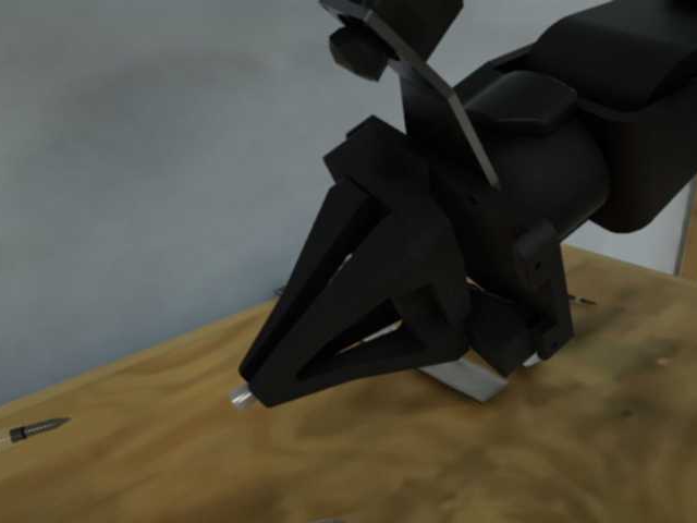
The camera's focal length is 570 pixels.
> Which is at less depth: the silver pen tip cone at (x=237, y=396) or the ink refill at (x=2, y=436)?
the ink refill
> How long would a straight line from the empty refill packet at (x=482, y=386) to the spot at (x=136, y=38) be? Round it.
0.25 m
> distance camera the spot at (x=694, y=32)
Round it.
0.20 m
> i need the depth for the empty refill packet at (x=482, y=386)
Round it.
0.29 m
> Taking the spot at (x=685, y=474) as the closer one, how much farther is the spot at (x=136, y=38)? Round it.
0.05 m
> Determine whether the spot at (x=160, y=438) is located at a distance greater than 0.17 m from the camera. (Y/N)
Y
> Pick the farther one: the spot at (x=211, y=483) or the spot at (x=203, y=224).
the spot at (x=203, y=224)
